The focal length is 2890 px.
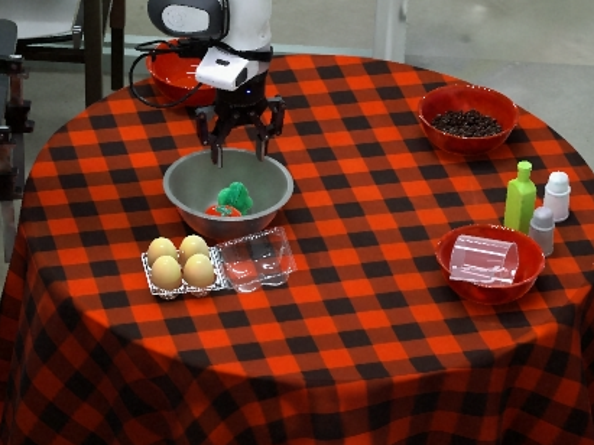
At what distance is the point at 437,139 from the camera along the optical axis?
457.5 cm

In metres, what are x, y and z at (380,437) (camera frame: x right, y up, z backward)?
(0.120, -0.308, -4.143)

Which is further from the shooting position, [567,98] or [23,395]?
[567,98]

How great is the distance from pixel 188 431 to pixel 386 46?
2059mm

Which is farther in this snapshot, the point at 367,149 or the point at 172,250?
the point at 367,149

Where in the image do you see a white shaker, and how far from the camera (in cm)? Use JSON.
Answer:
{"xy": [557, 194], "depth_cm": 443.4}

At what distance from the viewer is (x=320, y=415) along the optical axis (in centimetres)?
411.1

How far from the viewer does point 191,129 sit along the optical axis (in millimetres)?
4635

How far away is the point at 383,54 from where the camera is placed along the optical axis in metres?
6.122

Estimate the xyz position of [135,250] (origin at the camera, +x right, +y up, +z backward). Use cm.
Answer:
(-24.4, -4.2, -435.0)

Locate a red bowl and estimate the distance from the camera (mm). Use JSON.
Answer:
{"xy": [473, 291], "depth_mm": 4230}

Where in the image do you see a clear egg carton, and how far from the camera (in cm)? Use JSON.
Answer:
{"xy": [256, 250], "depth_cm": 432.0}

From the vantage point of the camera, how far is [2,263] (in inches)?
220.18

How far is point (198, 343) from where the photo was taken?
416.5 centimetres

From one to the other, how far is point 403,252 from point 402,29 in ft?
5.806

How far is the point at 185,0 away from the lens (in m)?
4.159

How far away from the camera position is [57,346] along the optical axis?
14.059ft

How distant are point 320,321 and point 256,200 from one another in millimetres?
306

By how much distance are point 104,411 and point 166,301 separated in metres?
0.204
